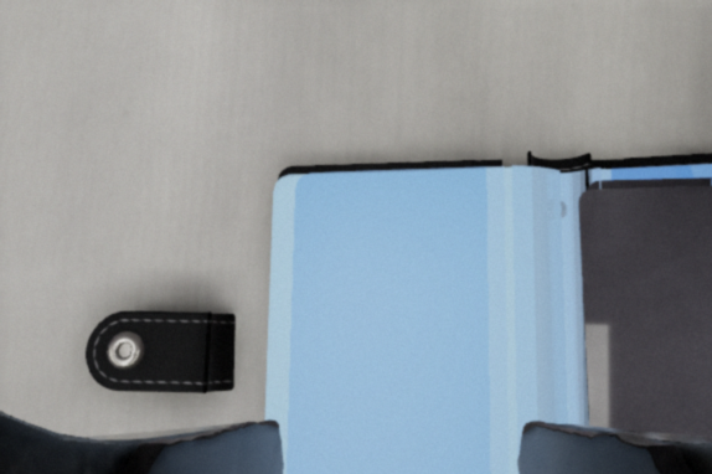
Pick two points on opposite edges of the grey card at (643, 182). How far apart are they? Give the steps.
Real size ≈ 2.7 cm
Edges: (601, 184), (710, 181)
Size in pixels = √((710 - 601)² + (184 - 181)²) = 109 px
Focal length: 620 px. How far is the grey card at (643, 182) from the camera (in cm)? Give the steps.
Depth = focal length · real size / size in pixels = 620 · 2.7 / 109 = 15.4 cm
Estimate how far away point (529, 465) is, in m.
0.112
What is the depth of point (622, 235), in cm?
15.5
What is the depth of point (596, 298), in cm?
15.4
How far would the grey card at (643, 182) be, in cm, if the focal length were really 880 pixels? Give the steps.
Depth = focal length · real size / size in pixels = 880 · 2.7 / 109 = 21.8 cm
